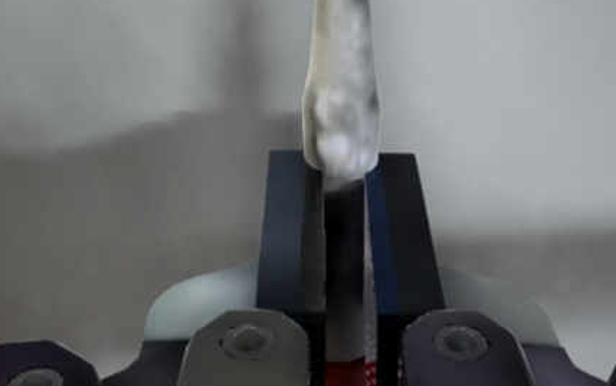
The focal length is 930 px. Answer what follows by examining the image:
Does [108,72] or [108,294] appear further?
[108,294]

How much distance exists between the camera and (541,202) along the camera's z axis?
160 millimetres

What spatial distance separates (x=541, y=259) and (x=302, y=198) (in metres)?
0.07

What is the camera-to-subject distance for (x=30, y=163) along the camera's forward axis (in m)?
0.16

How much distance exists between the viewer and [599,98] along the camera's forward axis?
14.9cm

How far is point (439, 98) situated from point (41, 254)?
0.252 ft

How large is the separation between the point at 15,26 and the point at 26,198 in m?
0.03

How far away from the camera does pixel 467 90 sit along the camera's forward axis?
14.8 cm

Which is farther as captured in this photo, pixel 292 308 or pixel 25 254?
pixel 25 254

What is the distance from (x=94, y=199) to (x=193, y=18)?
0.04 meters

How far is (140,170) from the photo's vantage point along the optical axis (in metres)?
0.16

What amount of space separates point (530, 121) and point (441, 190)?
1.9cm

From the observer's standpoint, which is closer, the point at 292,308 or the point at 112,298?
the point at 292,308

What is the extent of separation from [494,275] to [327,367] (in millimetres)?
46

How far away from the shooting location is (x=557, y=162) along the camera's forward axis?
155mm

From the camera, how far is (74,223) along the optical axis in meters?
0.17

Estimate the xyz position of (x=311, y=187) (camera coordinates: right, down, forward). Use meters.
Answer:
(0.000, -0.001, 0.117)

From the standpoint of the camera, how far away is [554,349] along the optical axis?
0.10 m

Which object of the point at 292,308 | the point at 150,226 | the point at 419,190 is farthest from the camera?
the point at 150,226

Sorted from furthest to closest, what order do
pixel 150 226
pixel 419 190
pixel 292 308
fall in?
pixel 150 226
pixel 419 190
pixel 292 308

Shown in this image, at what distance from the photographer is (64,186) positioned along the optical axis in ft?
0.53

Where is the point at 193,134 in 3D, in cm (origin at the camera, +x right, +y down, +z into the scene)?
(-1.9, -1.0, 15.4)

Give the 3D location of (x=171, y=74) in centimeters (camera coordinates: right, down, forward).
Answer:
(-2.2, -1.9, 14.8)
